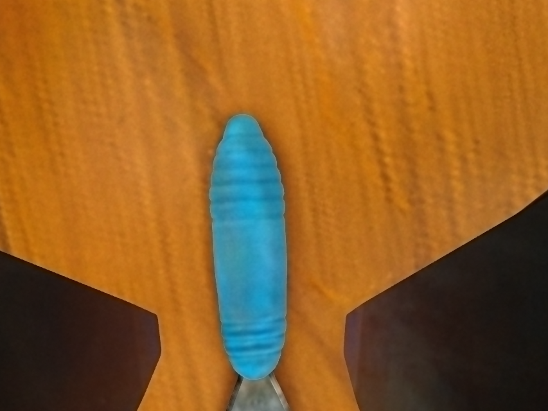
Measured from the camera, point (110, 0) is 119 mm away.
The direct distance between the fork at (250, 187) and point (112, 1) works out to 79 mm.
The camera sees the fork at (250, 187) at a depth of 106 mm.
The z-distance from the camera to point (136, 214) is 123 mm.
Point (248, 90) is at a depth of 121 mm.
Seen from the camera, point (461, 1) lies at a depth of 120 mm.
The 3D distance between point (268, 123) and point (461, 1) comes to 75 mm.
